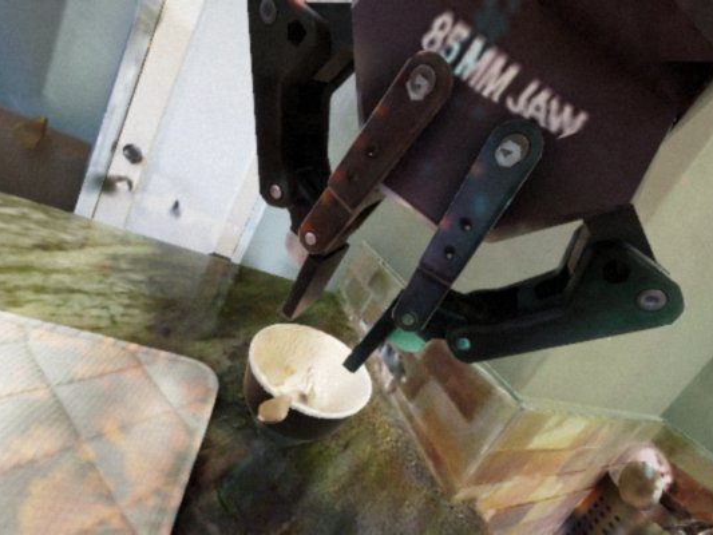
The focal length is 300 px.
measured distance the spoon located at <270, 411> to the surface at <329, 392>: 6.3 inches
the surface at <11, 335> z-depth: 9.3 inches
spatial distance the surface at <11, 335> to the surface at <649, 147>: 14.1 inches
